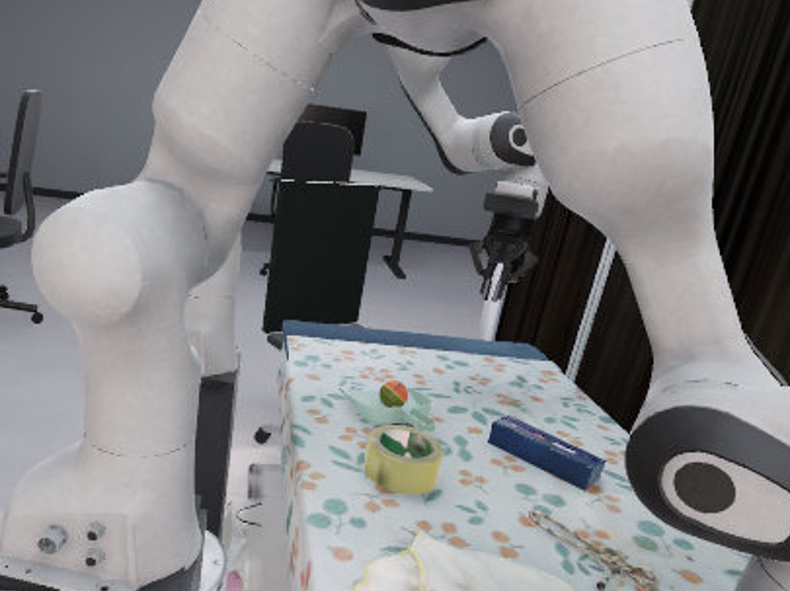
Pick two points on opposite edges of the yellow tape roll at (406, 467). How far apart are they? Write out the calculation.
True size ≈ 10.0 cm
Edge pixels: (366, 452), (440, 467)
Size in pixels = √((440 - 366)² + (467 - 452)²) = 76 px
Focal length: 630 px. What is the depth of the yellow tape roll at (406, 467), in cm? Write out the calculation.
Distance = focal length × true size / size in pixels = 630 × 10.0 / 76 = 82.9 cm
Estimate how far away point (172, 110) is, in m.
0.488
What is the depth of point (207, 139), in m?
0.487
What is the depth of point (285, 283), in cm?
215.0
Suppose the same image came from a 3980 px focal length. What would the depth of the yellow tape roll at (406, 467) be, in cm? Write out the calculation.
Distance = focal length × true size / size in pixels = 3980 × 10.0 / 76 = 523.7 cm
